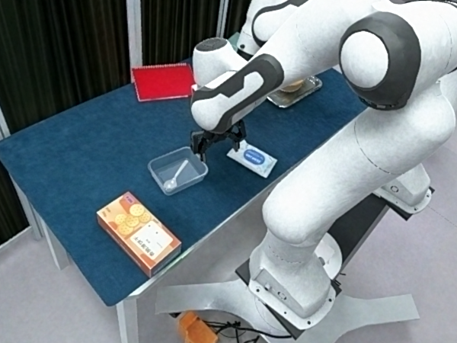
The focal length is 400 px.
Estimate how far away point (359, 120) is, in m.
0.595
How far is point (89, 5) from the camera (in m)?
1.237
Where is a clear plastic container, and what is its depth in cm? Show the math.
Pixel: (187, 176)
Opposite edges: (170, 152), (187, 187)
Apparent size = sqrt((187 - 170)**2 + (187 - 152)**2) = 39 px
Physical size ~ 11.3 cm
Distance = focal length * physical size / apparent size = 400 * 11.3 / 39 = 115.9 cm
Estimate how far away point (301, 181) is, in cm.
67.5
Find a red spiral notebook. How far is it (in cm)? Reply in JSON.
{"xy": [160, 82], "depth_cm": 140.2}
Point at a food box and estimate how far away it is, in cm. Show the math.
Pixel: (136, 234)
Opposite edges: (111, 202), (168, 263)
Apparent size = sqrt((168 - 111)**2 + (263 - 202)**2) = 83 px
Physical size ~ 20.5 cm
Distance = focal length * physical size / apparent size = 400 * 20.5 / 83 = 98.8 cm
